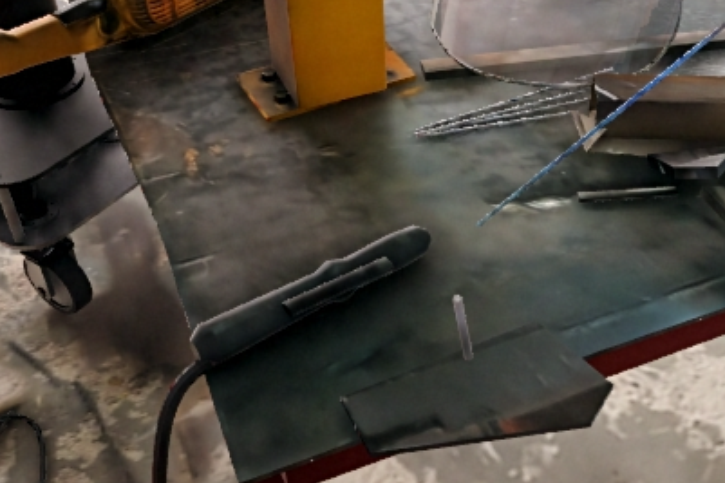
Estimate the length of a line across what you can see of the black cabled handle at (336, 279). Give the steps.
Physical size ≈ 22.4 cm
Edge pixels: (193, 351), (429, 233)
Apparent size = √((429 − 193)² + (351 − 233)²) = 264 px
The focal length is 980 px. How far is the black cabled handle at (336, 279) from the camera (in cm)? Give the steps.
Distance from the camera = focal length × physical size / apparent size = 980 × 22.4 / 264 = 83.2 cm
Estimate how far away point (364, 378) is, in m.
0.767
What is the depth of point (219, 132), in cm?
101.0
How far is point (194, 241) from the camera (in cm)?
88.4
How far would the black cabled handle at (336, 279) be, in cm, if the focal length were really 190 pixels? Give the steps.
Distance from the camera = focal length × physical size / apparent size = 190 × 22.4 / 264 = 16.1 cm
